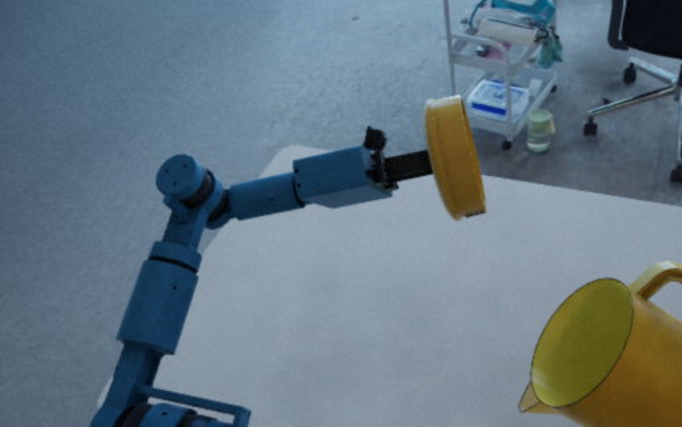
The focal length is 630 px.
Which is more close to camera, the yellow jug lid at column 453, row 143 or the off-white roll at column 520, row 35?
yellow jug lid

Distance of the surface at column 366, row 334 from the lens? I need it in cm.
105.4

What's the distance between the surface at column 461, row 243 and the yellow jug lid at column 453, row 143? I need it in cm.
50.6

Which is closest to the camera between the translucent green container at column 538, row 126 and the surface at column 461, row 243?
surface at column 461, row 243

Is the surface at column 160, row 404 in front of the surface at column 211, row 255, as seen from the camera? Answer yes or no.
yes

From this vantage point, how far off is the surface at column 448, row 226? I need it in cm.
118.4

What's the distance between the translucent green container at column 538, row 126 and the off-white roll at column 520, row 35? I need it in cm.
33.0

